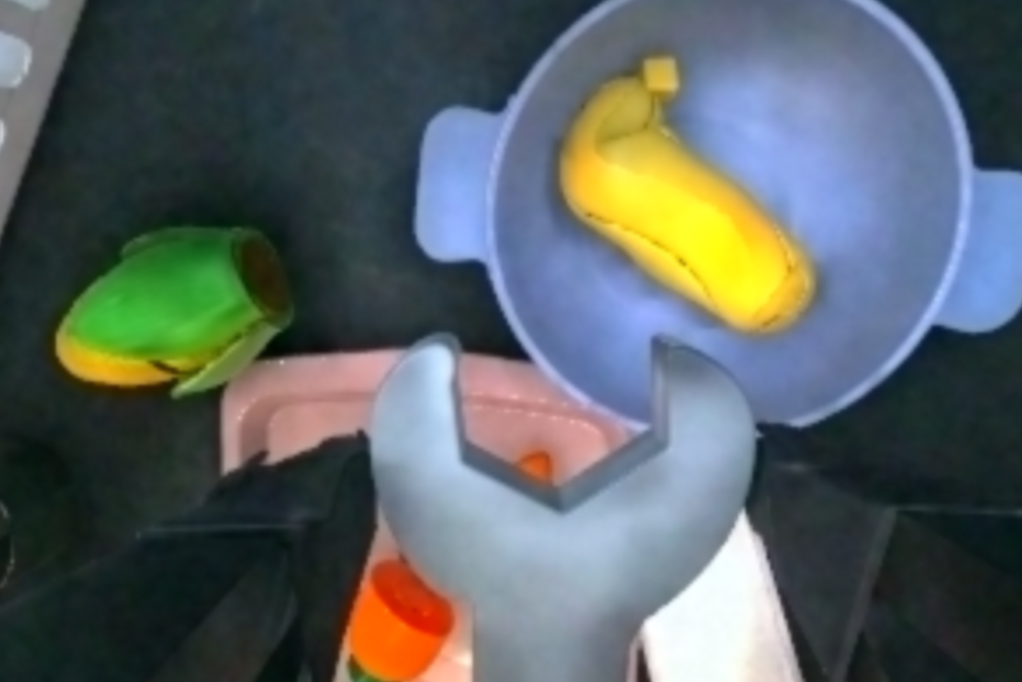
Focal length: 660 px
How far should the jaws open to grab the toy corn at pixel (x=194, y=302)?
3.4 cm
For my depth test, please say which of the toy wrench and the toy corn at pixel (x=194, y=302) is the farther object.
The toy corn
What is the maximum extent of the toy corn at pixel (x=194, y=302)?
5.5 cm
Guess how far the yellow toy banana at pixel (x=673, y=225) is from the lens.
17.7 cm
